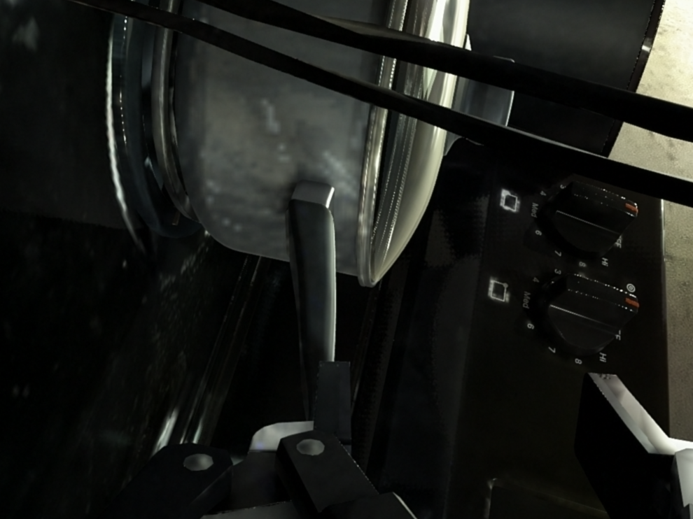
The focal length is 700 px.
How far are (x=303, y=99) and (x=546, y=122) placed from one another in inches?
12.49

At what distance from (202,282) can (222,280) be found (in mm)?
36

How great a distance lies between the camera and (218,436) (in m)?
0.407

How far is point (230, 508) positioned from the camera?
4.41 inches

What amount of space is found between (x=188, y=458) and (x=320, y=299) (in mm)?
113

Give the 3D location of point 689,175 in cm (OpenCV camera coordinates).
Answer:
(33.3, -8.2, 67.9)

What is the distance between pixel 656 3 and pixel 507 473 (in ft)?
1.007

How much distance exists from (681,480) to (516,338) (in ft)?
1.054

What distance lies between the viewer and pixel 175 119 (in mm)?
288

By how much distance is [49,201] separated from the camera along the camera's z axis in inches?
8.99

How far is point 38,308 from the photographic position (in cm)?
23.4

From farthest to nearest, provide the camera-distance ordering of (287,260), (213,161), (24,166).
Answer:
(287,260), (213,161), (24,166)

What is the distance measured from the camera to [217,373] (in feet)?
1.384

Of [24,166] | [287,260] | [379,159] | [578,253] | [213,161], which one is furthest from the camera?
[578,253]

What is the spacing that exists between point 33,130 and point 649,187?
18.7 centimetres

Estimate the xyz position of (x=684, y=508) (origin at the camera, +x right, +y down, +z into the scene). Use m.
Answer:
(0.049, 0.036, 0.101)

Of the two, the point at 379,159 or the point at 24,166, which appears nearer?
the point at 24,166

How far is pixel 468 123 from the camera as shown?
0.312 feet

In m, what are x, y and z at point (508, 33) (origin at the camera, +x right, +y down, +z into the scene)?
(0.109, -0.151, 0.469)

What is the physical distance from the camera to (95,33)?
237 mm

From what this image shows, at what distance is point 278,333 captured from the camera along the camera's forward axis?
1.453 feet

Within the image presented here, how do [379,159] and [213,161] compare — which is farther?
[213,161]
